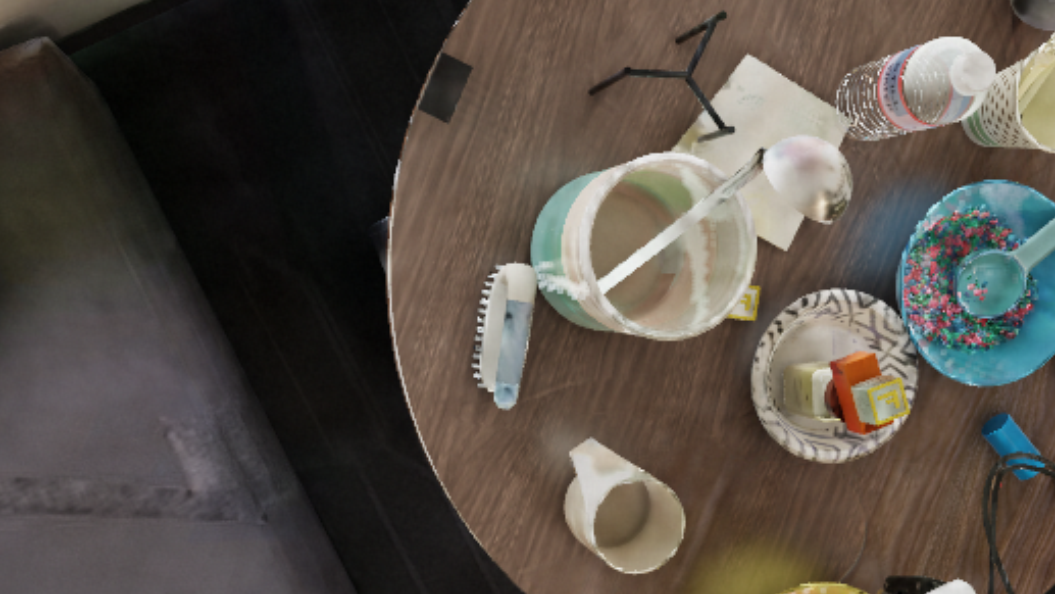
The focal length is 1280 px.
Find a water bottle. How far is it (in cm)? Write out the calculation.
Location: (866, 113)
Edges: (899, 53), (918, 130)
Size in the image = sqrt((918 - 899)^2 + (130 - 53)^2) = 79 px
Real size: about 6.0 cm
Depth = focal length * real size / size in the image = 1280 * 6.0 / 79 = 97.2 cm
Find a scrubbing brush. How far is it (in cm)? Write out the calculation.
Location: (507, 286)
Edges: (493, 395), (512, 263)
Size in the image = sqrt((512 - 493)^2 + (395 - 263)^2) = 133 px
Real size: about 10.6 cm
Depth = focal length * real size / size in the image = 1280 * 10.6 / 133 = 102.0 cm
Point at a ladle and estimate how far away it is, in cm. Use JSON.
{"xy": [819, 164], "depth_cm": 83.5}
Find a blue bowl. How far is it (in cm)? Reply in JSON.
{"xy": [1025, 219], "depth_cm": 112.8}
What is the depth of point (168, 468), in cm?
167.0
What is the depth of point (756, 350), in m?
1.13
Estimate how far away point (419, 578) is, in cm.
214.3
